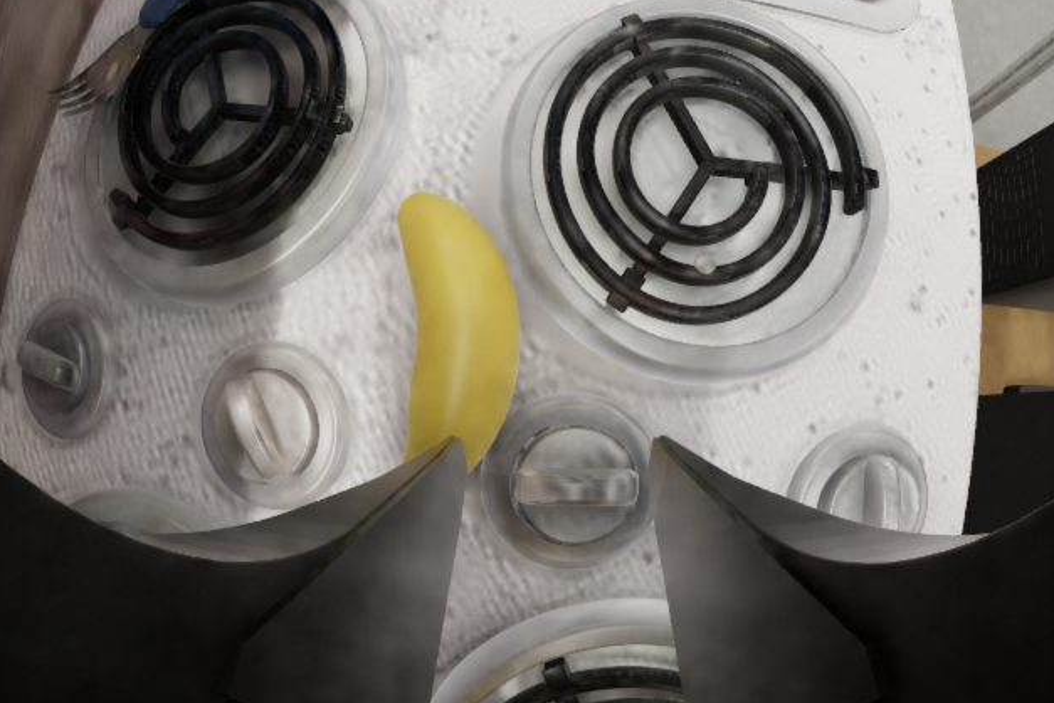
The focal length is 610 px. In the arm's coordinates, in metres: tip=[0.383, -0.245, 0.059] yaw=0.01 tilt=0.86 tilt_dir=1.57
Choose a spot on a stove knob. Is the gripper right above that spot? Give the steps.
Stove knob: at (580, 459)
Spot straight below the gripper: (556, 438)
Offset right in the image ≈ 0.006 m
Offset up in the image ≈ -0.006 m
Image right, in the arm's axes = (cos(yaw), sin(yaw)) = (cos(0.01), sin(0.01)) = (1.000, 0.010)
Image up, in the arm's axes = (-sin(yaw), cos(yaw)) = (-0.010, 1.000)
Move = offset right × image right + offset up × image up = 0.006 × (1.000, 0.010) + (-0.006) × (-0.010, 1.000) = (0.006, -0.006) m
New position = tip + move = (0.383, -0.245) + (0.006, -0.006) = (0.389, -0.251) m
Distance to move = √(0.006² + (-0.006)²) = 0.008 m
Lined up (within 0.02 m)? 0.008 < 0.02, so yes
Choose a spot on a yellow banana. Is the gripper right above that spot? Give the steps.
Yellow banana: at (458, 296)
Spot straight below the gripper: (556, 438)
Offset right in the image ≈ -0.026 m
Offset up in the image ≈ 0.036 m
Image right, in the arm's axes = (cos(yaw), sin(yaw)) = (cos(0.01), sin(0.01)) = (1.000, 0.010)
Image up, in the arm's axes = (-sin(yaw), cos(yaw)) = (-0.010, 1.000)
Move = offset right × image right + offset up × image up = -0.026 × (1.000, 0.010) + 0.036 × (-0.010, 1.000) = (-0.026, 0.036) m
New position = tip + move = (0.383, -0.245) + (-0.026, 0.036) = (0.357, -0.209) m
Distance to move = √((-0.026)² + 0.036²) = 0.044 m
Lined up (within 0.02 m)? 0.044 ≥ 0.02, so no
